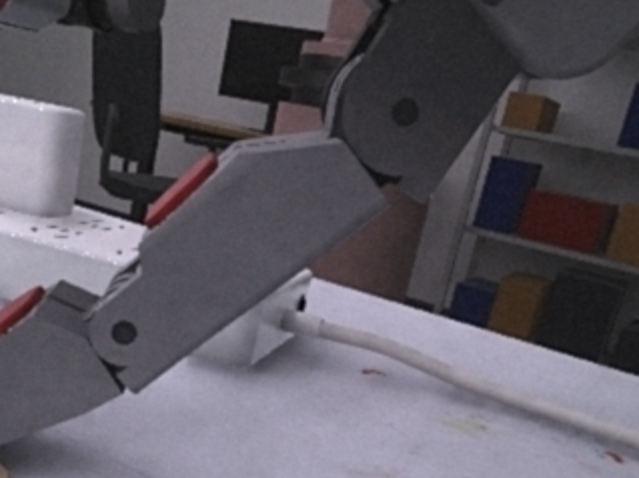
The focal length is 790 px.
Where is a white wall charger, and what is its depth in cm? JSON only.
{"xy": [19, 141], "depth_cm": 36.0}
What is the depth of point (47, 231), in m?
0.339
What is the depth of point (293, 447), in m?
0.244
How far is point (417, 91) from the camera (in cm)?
16.3
